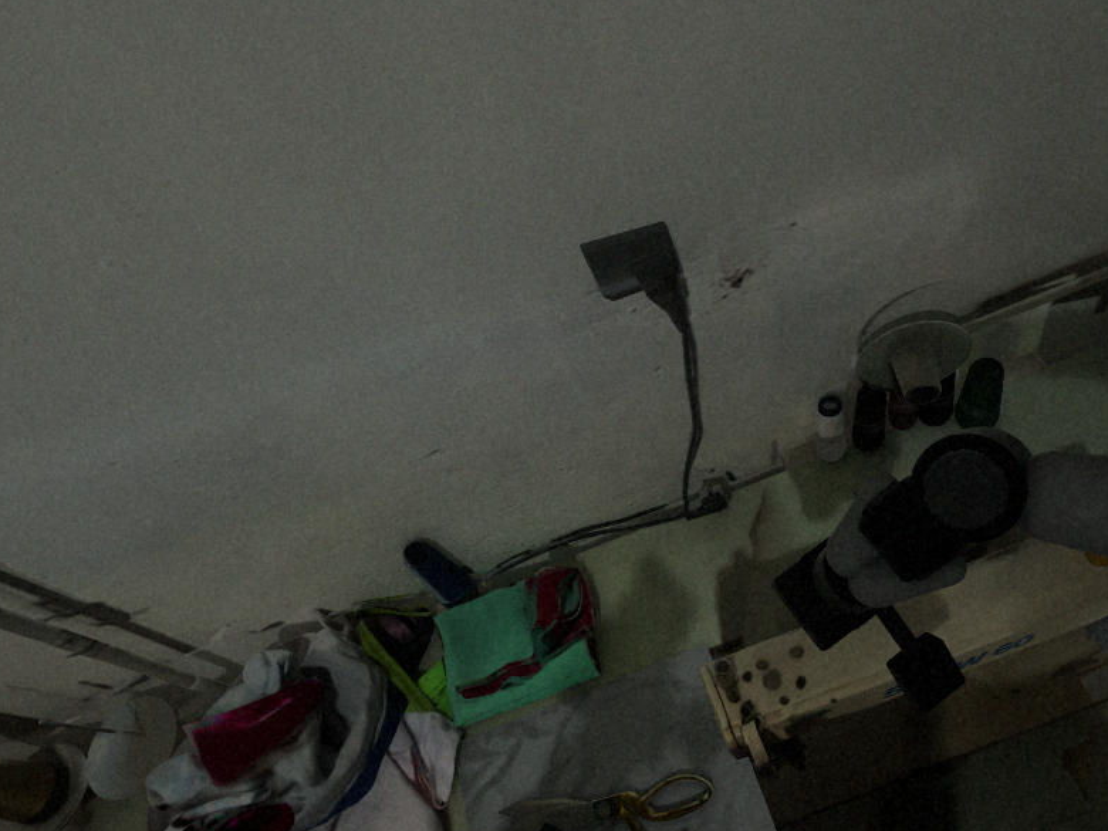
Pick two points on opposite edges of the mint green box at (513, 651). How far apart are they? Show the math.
Real span ≈ 14.8 cm
Edge pixels: (492, 591), (532, 702)
Apparent span = √((532 - 492)² + (702 - 591)²) = 118 px
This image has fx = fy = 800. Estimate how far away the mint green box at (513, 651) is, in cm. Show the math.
Distance from the camera = focal length · real span / apparent span = 800 · 14.8 / 118 = 100.3 cm
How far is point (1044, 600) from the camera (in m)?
0.71
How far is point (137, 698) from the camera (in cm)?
103.8
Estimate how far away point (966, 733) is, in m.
0.87
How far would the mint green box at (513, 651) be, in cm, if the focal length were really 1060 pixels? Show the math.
Distance from the camera = focal length · real span / apparent span = 1060 · 14.8 / 118 = 132.9 cm
